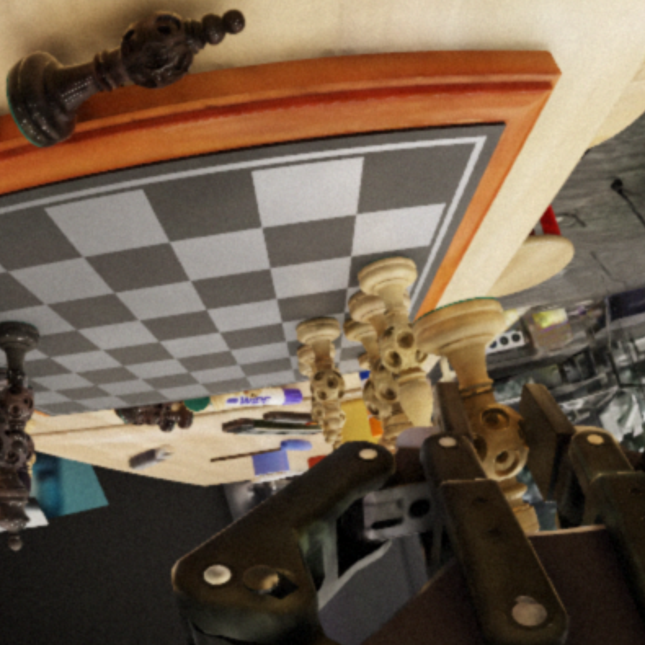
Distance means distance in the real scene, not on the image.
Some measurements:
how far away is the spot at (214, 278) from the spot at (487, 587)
About 20.7 centimetres
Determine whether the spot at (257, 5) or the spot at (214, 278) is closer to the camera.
The spot at (257, 5)
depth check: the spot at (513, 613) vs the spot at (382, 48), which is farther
The spot at (382, 48)
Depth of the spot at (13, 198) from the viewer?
About 16.2 centimetres
